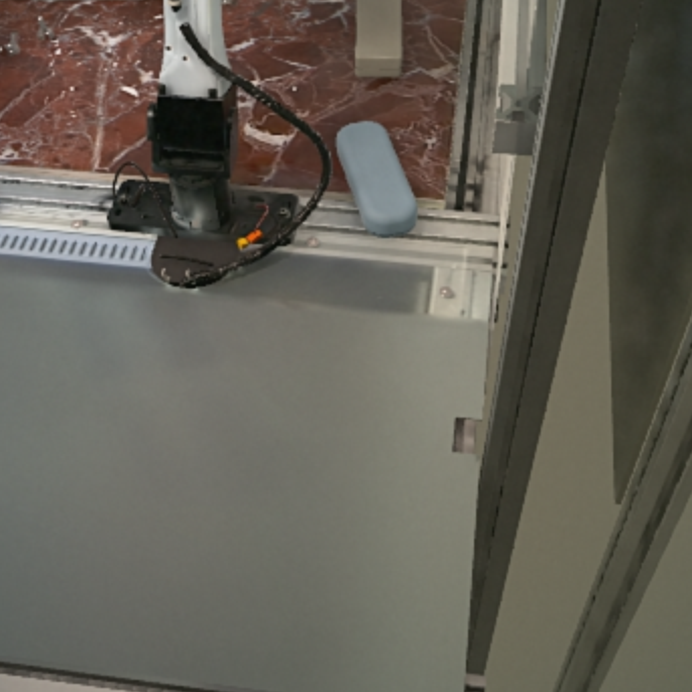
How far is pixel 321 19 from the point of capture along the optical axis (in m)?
1.37

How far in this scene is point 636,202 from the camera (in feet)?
3.39

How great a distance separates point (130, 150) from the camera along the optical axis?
121.5 centimetres

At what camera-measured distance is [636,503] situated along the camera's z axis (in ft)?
3.02

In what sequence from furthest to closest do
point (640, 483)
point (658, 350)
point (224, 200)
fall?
1. point (224, 200)
2. point (640, 483)
3. point (658, 350)

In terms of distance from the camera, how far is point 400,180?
1.12m

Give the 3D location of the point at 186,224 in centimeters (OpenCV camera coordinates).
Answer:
(-16.9, -12.8, 110.6)

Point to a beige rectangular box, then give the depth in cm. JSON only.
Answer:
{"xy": [384, 55], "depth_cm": 127.0}

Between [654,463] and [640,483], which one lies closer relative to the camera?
[654,463]

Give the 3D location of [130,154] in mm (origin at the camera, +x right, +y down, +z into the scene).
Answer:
(-250, -222, 1211)

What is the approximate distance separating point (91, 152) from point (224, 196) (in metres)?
0.22

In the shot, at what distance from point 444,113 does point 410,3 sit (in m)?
0.23

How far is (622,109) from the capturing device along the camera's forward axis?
1191 mm

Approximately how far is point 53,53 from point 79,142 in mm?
186

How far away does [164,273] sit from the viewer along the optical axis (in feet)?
3.57

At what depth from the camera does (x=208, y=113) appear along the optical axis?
1025 millimetres

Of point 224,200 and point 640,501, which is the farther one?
point 224,200

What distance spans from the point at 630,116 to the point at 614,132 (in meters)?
0.11

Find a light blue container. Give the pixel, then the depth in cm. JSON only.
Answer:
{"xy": [372, 186], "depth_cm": 111.9}
